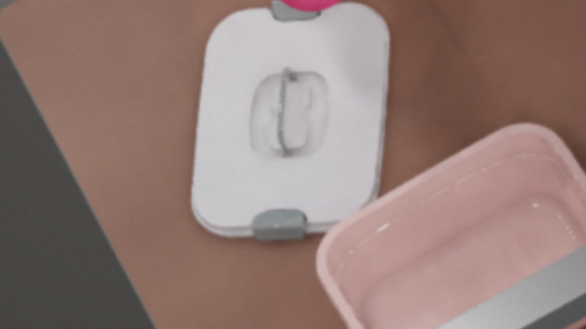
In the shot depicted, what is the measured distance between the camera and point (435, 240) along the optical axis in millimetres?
4353

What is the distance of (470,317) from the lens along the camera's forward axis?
2.988 metres

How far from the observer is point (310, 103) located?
4.519 metres

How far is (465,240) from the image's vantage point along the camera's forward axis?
4370mm

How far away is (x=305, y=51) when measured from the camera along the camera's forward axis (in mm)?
4552

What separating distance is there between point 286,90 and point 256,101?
0.140ft

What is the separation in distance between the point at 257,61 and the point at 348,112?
0.491ft

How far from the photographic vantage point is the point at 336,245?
426.3 centimetres

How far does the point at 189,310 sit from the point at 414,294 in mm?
284

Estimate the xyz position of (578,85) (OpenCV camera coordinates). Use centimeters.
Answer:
(35.5, -9.8, 444.7)

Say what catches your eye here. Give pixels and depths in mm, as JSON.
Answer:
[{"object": "white box lid", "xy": [316, 82], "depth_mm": 4536}]

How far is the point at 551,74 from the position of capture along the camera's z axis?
175.76 inches

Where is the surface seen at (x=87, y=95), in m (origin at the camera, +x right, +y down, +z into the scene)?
(-0.266, -0.090, 4.615)

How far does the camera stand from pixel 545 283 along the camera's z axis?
2.987m

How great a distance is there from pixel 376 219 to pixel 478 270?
15.9 centimetres
